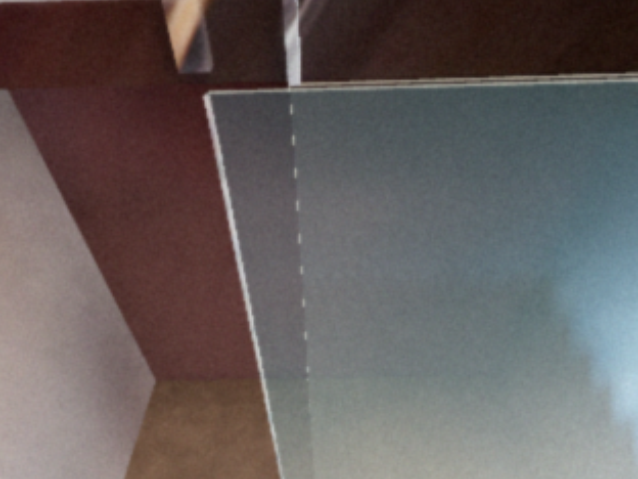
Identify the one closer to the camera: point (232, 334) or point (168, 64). The nearer one is point (168, 64).
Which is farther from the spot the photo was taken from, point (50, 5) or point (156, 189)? Point (156, 189) lies farther out.
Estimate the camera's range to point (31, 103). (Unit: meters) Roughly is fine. The camera is 0.54 metres from point (31, 103).
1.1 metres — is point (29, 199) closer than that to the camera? Yep
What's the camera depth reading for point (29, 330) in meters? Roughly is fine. Somewhere near 0.53 metres.
